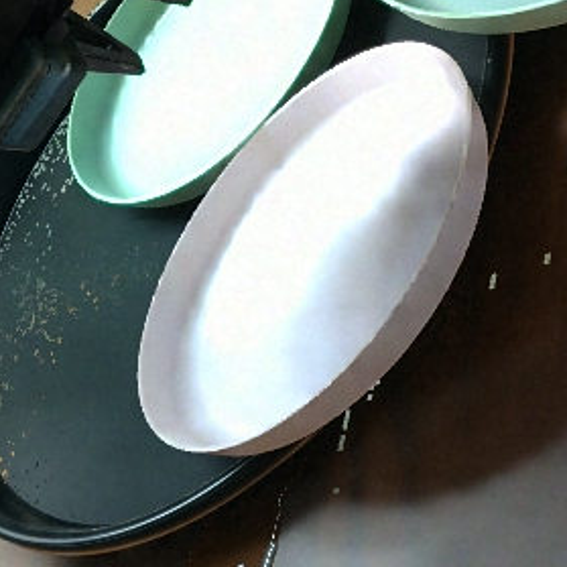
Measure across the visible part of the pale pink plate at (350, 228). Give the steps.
Physical size ≈ 18.3 cm
Edges: (175, 446), (459, 68)
Size in pixels = √((459 - 175)² + (446 - 68)²) = 473 px
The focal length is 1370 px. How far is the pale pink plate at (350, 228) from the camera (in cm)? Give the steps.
Distance from the camera = focal length × physical size / size in pixels = 1370 × 18.3 / 473 = 53.0 cm
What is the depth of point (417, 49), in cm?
53.9
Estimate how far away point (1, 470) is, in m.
0.66
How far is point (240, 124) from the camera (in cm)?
65.3
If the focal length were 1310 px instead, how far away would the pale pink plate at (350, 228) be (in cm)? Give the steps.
Distance from the camera = focal length × physical size / size in pixels = 1310 × 18.3 / 473 = 50.7 cm
